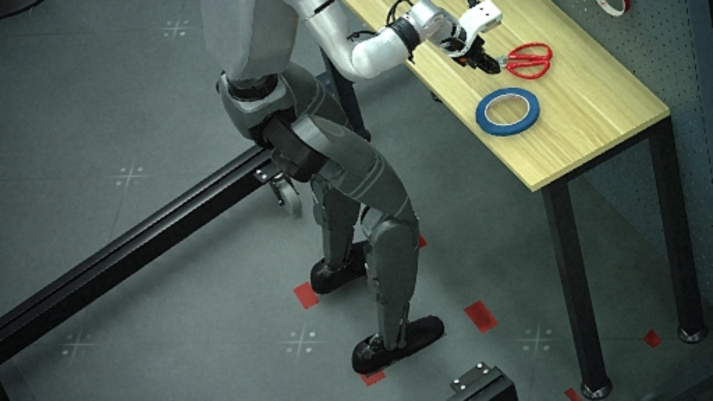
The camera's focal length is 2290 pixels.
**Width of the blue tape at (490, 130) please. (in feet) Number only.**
0.4

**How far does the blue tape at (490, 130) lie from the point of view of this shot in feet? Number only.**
13.5

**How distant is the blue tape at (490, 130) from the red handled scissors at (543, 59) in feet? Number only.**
0.7

